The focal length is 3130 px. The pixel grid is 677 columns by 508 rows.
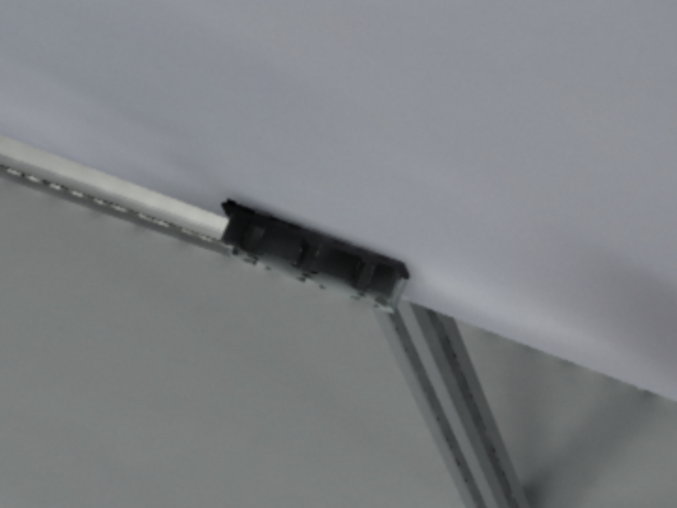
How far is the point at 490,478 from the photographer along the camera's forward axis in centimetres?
205.1

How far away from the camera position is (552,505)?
2.261m

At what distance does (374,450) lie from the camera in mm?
2297

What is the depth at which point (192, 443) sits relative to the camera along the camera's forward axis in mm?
2322

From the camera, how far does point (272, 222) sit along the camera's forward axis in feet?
5.068

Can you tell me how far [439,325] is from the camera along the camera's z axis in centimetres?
181.6

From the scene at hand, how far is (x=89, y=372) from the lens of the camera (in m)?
2.355

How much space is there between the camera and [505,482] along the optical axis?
2.127 m
